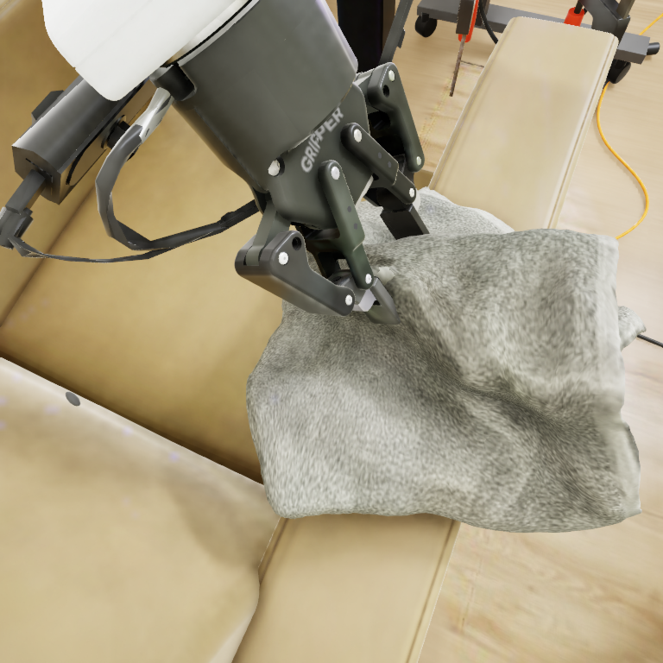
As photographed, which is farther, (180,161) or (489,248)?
(180,161)

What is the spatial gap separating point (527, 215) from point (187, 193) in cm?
53.0

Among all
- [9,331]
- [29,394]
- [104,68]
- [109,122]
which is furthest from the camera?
[9,331]

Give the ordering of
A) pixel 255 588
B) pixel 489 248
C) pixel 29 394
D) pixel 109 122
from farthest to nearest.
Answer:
pixel 29 394, pixel 255 588, pixel 489 248, pixel 109 122

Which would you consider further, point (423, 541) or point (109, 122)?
point (423, 541)

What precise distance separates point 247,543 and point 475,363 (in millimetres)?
194

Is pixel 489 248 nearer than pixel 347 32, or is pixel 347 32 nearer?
pixel 489 248

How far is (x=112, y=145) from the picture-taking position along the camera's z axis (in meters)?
0.23

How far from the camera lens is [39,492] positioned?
26.5cm

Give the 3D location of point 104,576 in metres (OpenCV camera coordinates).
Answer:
(-0.109, 0.118, 0.228)

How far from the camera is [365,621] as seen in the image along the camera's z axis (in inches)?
10.82

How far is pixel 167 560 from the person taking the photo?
0.837 feet

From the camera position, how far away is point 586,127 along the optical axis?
0.42m

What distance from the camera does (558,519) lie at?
0.867ft

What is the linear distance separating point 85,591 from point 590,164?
1425 mm

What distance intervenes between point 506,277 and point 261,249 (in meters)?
0.13

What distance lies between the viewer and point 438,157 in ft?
4.31

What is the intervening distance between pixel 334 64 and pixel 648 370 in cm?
109.3

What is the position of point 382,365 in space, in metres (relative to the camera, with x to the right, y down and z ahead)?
(0.032, 0.022, 0.304)

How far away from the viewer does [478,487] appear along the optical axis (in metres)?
0.26

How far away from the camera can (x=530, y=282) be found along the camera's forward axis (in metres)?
0.24

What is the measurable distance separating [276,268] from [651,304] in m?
1.16

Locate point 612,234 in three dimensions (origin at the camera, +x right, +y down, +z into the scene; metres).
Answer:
(0.688, -0.238, 1.163)
